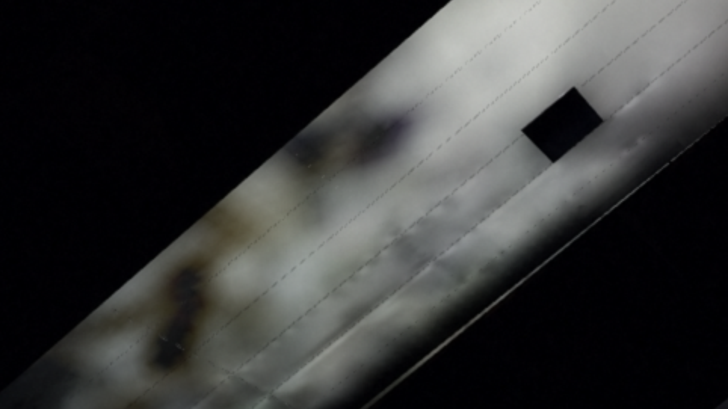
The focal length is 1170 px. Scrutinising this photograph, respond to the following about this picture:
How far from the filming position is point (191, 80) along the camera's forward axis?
6.734 ft

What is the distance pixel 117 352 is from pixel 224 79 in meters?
0.502

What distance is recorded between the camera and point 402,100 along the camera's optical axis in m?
1.868

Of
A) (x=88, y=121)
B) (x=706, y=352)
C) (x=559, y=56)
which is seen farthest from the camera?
(x=706, y=352)

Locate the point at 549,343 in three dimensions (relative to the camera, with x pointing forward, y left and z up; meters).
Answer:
(2.630, -0.417, -0.312)

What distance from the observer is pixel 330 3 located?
1.915 metres

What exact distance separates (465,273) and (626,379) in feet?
2.899

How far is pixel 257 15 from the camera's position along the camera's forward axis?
2025mm

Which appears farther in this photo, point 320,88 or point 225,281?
point 225,281

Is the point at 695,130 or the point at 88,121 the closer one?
the point at 88,121

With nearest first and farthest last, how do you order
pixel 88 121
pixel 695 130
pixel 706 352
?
pixel 88 121, pixel 695 130, pixel 706 352

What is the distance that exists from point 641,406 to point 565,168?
38.08 inches

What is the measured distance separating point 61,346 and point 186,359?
0.226 m

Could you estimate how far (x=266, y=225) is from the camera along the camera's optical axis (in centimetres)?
194.9

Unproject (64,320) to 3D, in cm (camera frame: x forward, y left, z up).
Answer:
(194.1, 49.0, -18.9)

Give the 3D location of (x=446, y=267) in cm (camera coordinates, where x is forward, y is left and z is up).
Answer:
(215.4, -15.2, -11.6)

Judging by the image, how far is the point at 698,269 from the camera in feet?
8.158

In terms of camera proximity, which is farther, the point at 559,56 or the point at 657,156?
the point at 657,156

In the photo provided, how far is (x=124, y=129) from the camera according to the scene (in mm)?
1872

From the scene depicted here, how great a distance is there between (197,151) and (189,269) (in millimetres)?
196

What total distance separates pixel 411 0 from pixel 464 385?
1204 millimetres

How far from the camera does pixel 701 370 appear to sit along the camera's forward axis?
9.075 ft

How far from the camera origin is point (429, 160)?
197.0cm
